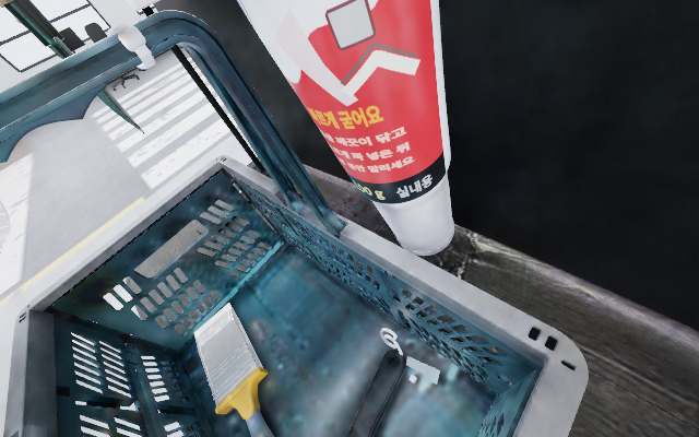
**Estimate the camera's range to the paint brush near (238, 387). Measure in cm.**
24.2 cm

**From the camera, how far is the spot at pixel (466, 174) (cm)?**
23.1 cm

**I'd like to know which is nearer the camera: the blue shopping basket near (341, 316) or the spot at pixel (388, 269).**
the spot at pixel (388, 269)

